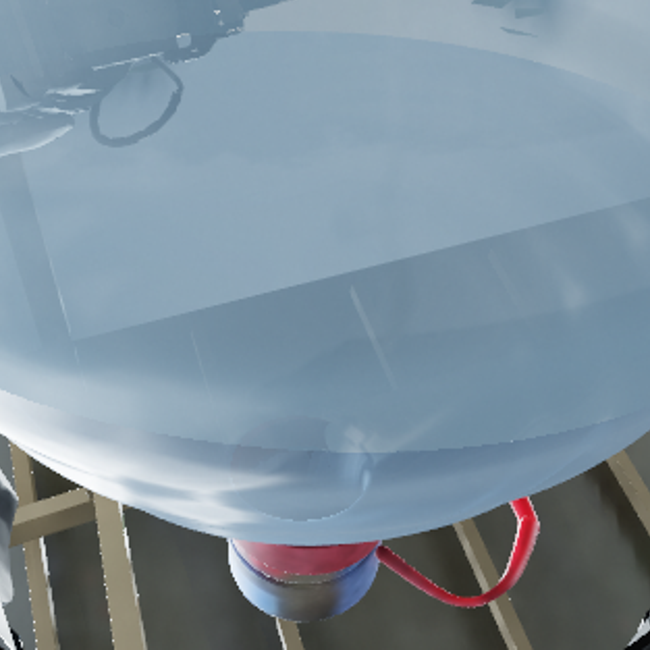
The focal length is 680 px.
**Question:** What's the approach distance from the fingertips to the spot at pixel (345, 574)? (in m)
**Answer:** 0.015 m

**Question:** What is the separation between the fingertips and the spot at pixel (281, 557)? (in m)
**Answer:** 0.155 m

**Question:** How far must I push the gripper forward so the fingertips line up with the spot at pixel (368, 547)? (in m)
**Answer:** 0.019 m

**Question:** Looking at the image, how far left or right of the fingertips is the spot at pixel (368, 547)? (in m)
**Answer:** right: 0.018 m

**Question:** sideways offset the spot at pixel (345, 574) vs gripper
(in m)
**Answer:** right: 0.010 m

